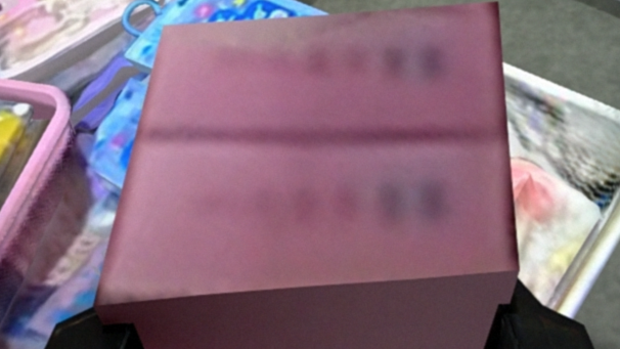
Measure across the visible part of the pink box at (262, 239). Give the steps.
Actual span ≈ 6.5 cm
Opposite edges: (106, 252), (515, 219)
Span in the image = √((515 − 106)² + (252 − 219)²) = 410 px
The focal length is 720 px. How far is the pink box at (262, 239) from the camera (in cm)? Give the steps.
Depth = focal length × actual span / span in the image = 720 × 6.5 / 410 = 11.4 cm
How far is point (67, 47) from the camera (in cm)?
56.8
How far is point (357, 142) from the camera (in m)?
0.124
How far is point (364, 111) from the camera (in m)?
0.128
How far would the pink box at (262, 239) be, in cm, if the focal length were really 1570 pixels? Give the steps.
Depth = focal length × actual span / span in the image = 1570 × 6.5 / 410 = 24.9 cm
